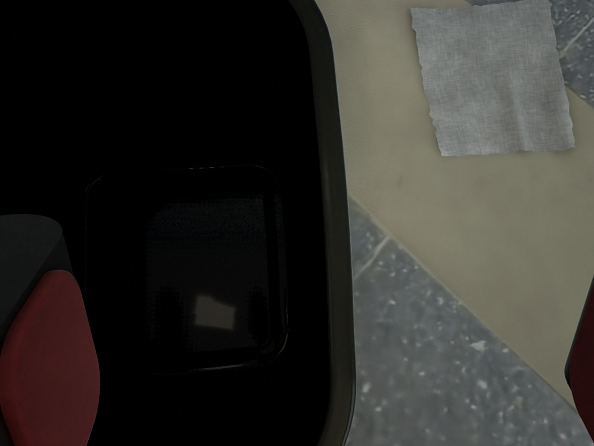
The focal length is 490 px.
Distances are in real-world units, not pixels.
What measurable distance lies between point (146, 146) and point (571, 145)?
13.48 inches

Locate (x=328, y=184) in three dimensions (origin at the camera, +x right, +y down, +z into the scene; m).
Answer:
(0.011, -0.014, 0.175)

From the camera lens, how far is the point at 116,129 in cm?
33.8

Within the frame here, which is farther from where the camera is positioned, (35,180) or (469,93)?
(469,93)

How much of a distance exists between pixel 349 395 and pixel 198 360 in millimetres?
252

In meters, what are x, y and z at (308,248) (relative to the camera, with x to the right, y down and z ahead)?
(0.005, 0.012, 0.229)

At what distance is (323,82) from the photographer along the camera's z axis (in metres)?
0.18

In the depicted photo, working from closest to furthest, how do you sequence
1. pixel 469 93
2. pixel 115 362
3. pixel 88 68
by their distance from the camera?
pixel 88 68 < pixel 115 362 < pixel 469 93

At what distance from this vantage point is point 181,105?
0.31 metres

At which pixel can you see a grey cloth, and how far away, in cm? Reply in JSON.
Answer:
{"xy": [491, 61], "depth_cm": 42.8}

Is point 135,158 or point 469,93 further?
point 469,93

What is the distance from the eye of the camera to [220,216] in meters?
0.41

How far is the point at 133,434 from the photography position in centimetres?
25.1

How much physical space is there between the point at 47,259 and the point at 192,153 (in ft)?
1.03

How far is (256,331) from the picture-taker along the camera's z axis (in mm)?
391

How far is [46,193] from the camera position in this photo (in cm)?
36.0

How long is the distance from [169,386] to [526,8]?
434mm

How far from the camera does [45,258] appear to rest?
85 mm
